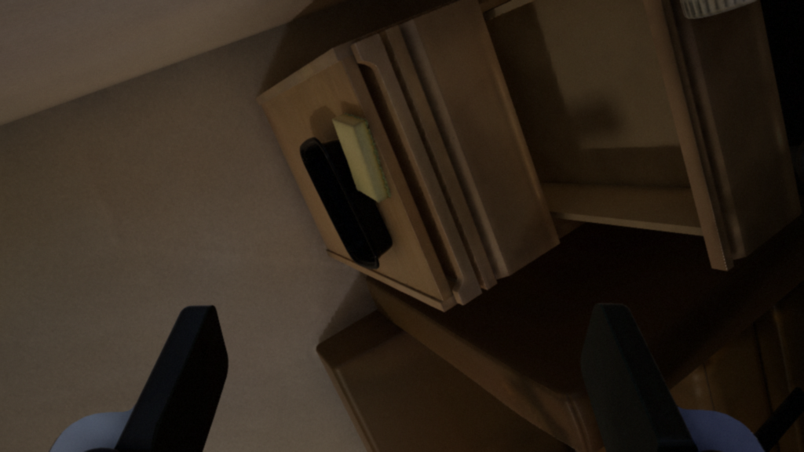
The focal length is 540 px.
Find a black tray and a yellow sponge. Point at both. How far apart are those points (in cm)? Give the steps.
Black tray: pixel (362, 215), depth: about 80.4 cm
Yellow sponge: pixel (362, 148), depth: about 70.4 cm
Offset across the image: about 8.5 cm
Depth offset = 80.4 - 70.4 = 10.0 cm
Distance = sqrt(offset across the image^2 + depth offset^2) = sqrt(8.5^2 + 10.0^2) = 13.1 cm
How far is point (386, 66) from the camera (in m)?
0.687
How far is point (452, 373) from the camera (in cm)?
124.9
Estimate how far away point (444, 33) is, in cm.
71.6
